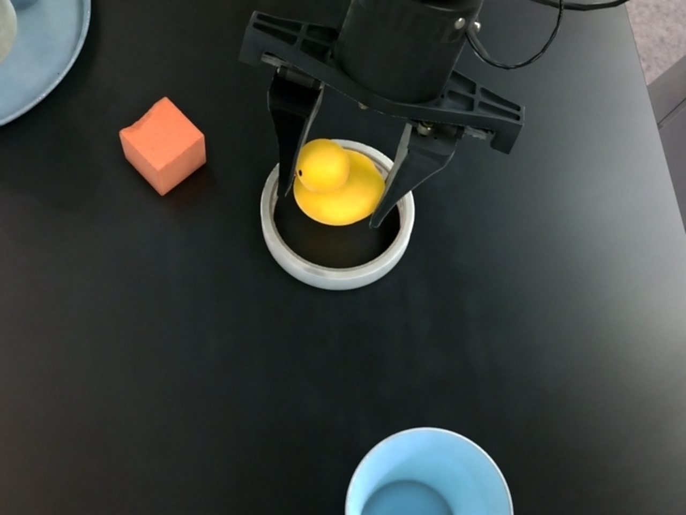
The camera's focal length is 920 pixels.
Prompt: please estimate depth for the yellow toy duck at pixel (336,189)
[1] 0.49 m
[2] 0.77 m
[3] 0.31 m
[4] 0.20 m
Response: 1

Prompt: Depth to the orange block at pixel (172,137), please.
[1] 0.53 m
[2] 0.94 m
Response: 1

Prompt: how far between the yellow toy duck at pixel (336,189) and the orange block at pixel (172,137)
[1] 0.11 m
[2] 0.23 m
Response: 1

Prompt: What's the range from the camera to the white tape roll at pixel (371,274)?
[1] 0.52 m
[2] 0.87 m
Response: 1

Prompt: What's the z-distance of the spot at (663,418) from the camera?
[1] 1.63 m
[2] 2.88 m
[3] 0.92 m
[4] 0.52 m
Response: 4

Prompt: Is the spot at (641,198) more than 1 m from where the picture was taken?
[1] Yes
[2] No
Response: 2

